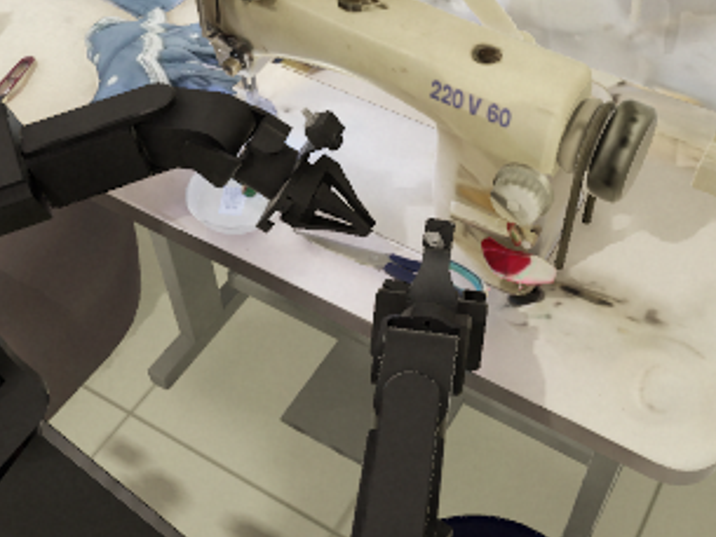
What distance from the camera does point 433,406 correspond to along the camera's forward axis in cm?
67.8

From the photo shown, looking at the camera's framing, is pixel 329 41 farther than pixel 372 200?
No

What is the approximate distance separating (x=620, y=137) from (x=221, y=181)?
0.379m

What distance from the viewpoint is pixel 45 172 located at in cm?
87.7

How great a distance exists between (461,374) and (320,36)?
15.00 inches

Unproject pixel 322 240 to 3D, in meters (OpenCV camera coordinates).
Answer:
(-0.037, -0.031, 0.982)

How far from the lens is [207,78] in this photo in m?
1.127

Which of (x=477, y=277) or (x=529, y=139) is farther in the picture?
(x=477, y=277)

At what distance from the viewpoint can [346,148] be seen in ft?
3.540

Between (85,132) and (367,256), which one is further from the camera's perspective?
(367,256)

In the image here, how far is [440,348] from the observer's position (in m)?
0.731

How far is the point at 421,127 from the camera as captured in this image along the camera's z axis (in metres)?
1.099

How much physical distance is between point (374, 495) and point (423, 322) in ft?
0.630

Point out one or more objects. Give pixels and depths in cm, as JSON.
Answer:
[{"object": "handwheel", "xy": [635, 139], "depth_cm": 79.3}]

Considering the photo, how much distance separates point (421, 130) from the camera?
1.096 metres

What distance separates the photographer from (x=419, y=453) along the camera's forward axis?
2.134 feet

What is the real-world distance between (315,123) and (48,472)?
466 mm

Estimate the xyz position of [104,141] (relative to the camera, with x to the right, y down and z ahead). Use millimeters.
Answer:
(-238, -120, 873)
